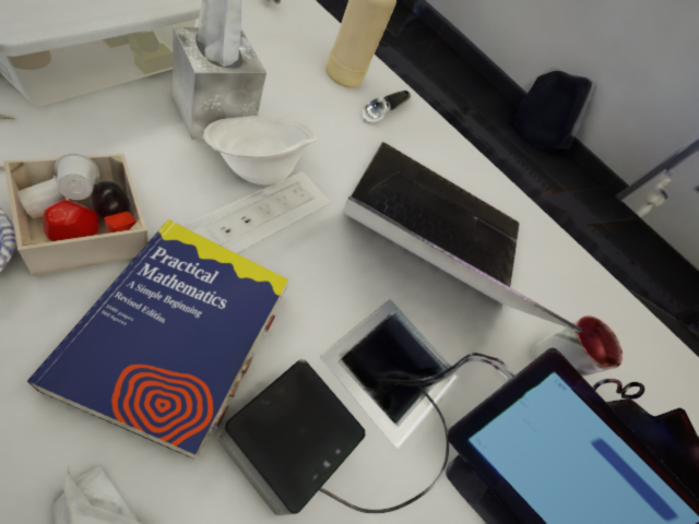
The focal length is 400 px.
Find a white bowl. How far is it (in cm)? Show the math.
Position in the image: (239, 142)
Edge pixels: (231, 118), (293, 167)
Size in pixels = sqrt((293 - 231)^2 + (167 - 118)^2) = 79 px
True size ≈ 13.3 cm
Distance from the camera = focal length * true size / size in pixels = 400 * 13.3 / 79 = 67.3 cm
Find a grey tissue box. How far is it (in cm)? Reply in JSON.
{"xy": [208, 62], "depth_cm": 60.2}
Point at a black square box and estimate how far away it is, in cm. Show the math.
Position in the image: (288, 428)
Edge pixels: (247, 480), (340, 400)
Size in pixels = sqrt((340 - 247)^2 + (480 - 400)^2) = 123 px
True size ≈ 13.3 cm
Distance from the camera = focal length * true size / size in pixels = 400 * 13.3 / 123 = 43.3 cm
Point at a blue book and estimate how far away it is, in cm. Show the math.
Position in the image: (156, 357)
Edge pixels: (112, 423), (208, 239)
Size in pixels = sqrt((208 - 112)^2 + (423 - 239)^2) = 208 px
True size ≈ 24.2 cm
Distance from the camera = focal length * true size / size in pixels = 400 * 24.2 / 208 = 46.5 cm
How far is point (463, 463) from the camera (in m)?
0.561
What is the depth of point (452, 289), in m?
0.721
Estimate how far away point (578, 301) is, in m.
0.825
